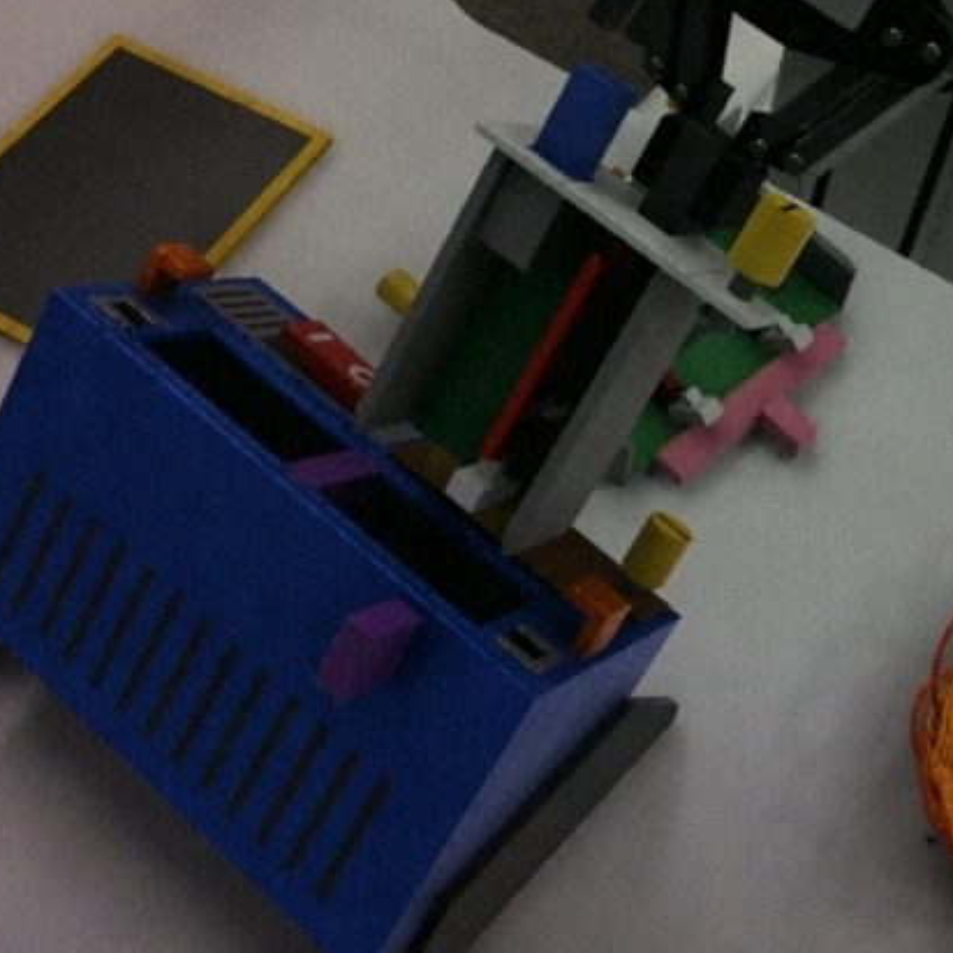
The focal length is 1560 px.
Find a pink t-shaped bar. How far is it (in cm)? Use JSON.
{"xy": [789, 373], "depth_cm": 64.3}
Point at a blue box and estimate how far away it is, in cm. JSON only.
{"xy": [292, 690], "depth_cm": 43.9}
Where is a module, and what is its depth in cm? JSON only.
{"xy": [565, 352], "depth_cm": 41.7}
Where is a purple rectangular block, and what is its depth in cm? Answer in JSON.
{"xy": [355, 482], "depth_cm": 46.0}
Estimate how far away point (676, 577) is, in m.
0.597
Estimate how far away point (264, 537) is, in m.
0.438
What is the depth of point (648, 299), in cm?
39.3
